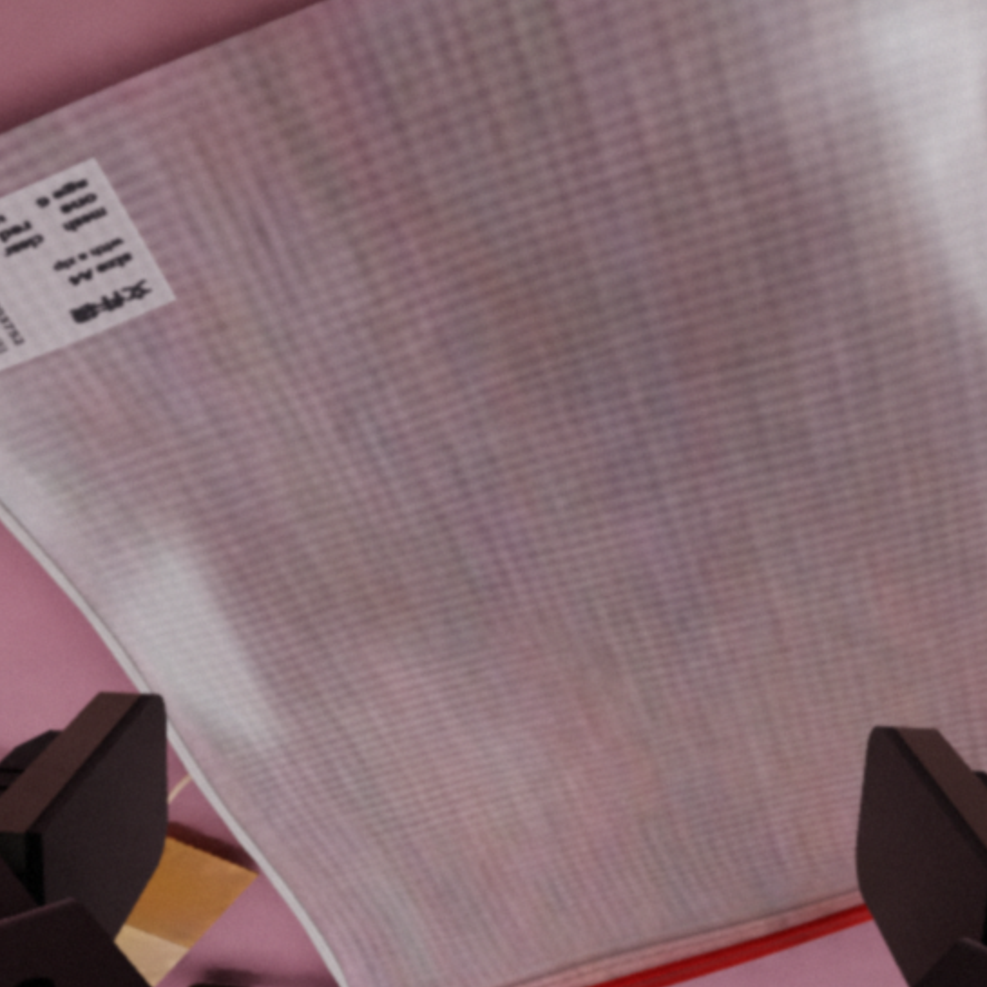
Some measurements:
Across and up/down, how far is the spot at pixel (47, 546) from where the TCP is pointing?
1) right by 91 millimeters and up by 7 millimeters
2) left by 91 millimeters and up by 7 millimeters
2

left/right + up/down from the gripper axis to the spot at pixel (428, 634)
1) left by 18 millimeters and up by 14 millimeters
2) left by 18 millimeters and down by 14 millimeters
2

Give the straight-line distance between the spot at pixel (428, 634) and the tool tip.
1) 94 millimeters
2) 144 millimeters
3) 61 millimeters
1

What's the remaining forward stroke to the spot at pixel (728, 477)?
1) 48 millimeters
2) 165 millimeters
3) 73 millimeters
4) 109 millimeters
3

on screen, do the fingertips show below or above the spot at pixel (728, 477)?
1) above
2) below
2

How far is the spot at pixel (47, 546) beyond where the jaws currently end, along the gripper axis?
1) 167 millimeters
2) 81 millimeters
2

